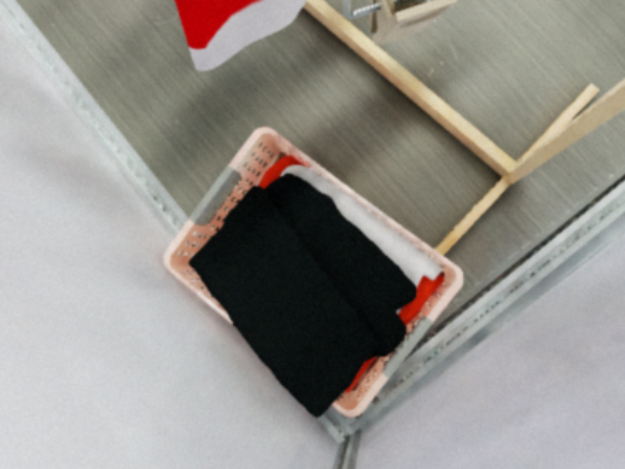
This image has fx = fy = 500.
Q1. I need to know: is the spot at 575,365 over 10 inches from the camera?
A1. Yes.

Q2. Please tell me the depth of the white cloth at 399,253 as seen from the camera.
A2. 22.7 inches or so.

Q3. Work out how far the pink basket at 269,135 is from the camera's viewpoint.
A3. Maybe 23.4 inches.

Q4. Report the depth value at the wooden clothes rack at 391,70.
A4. Around 24.2 inches.

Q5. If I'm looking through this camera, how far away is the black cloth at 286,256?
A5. Close to 22.6 inches.

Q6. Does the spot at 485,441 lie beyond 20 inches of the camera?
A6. No.

